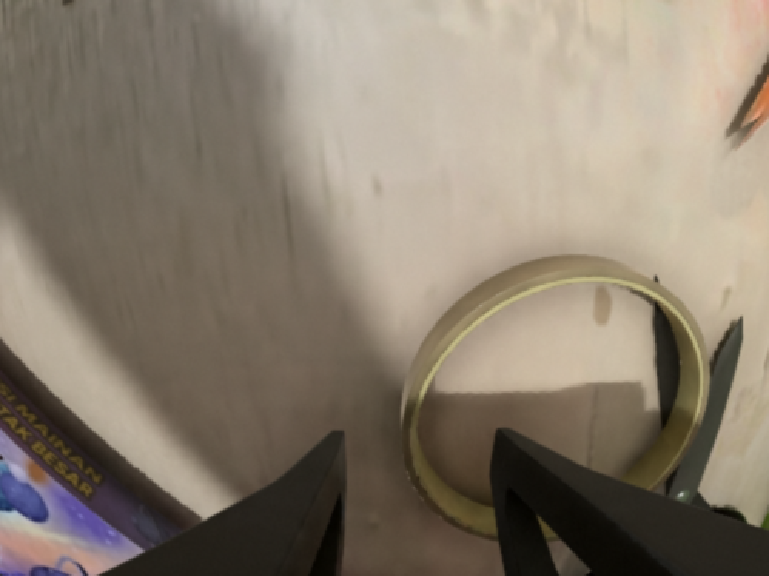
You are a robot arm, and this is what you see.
up/down move to align with the orange ribbon strips at x=766, y=105 (tool frame): 3 inches up.
planar TCP move to the spot at x=201, y=0: 2 inches left / 4 inches up.
jaw tip to the spot at x=211, y=102 distance: 4 inches.
gripper lateral delta to the orange ribbon strips at x=766, y=105: 3 inches right.
the tape roll left or right of hand: Right.
